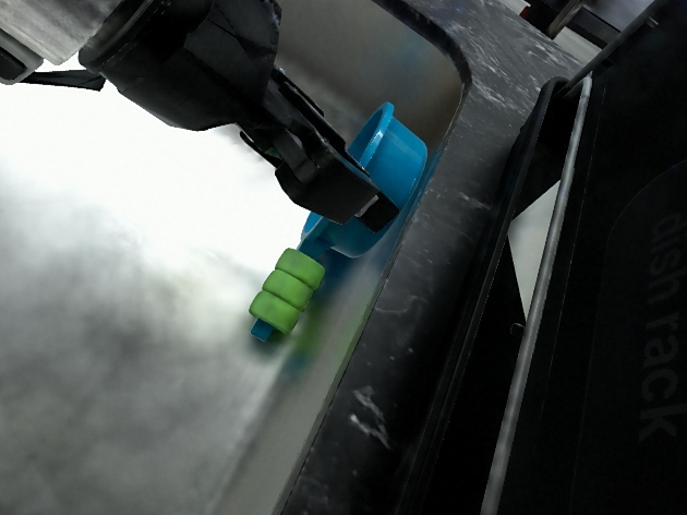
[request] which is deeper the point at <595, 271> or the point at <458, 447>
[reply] the point at <458, 447>
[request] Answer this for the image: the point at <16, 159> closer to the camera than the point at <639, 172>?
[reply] no
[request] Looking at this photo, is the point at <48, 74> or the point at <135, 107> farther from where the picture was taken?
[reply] the point at <135, 107>
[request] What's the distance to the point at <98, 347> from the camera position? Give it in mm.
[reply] 297 millimeters
